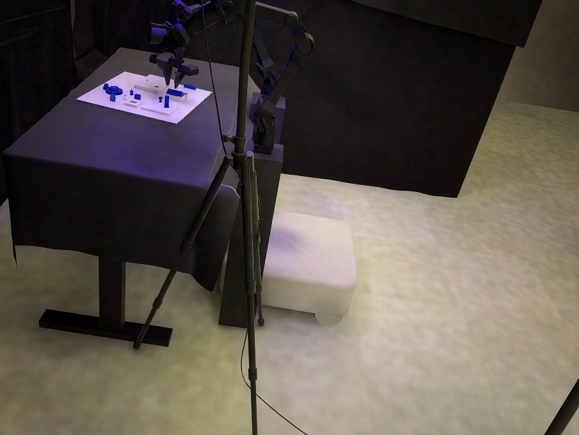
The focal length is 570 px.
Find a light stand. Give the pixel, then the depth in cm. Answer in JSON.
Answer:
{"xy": [240, 159], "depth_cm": 151.3}

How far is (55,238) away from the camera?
173.1 centimetres

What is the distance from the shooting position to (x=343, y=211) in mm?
3187

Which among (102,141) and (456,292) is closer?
(102,141)

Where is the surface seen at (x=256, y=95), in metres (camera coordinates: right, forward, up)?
(-0.139, 2.373, 0.508)

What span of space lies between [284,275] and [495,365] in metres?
0.935

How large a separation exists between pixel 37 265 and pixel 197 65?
3.687 feet

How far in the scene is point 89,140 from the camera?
5.817ft

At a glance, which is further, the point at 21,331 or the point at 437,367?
the point at 437,367

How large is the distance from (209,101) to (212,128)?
0.259 metres

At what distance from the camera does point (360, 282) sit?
8.672 ft

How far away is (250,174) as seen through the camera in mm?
1586

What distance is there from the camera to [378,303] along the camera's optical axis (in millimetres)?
2531

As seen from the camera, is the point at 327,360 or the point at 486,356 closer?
the point at 327,360

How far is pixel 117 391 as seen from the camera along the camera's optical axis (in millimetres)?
1885

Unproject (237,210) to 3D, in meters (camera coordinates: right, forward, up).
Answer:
(-0.179, 1.968, 0.023)

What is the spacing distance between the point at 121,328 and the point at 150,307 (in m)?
0.202

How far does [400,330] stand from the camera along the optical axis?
240.1 centimetres
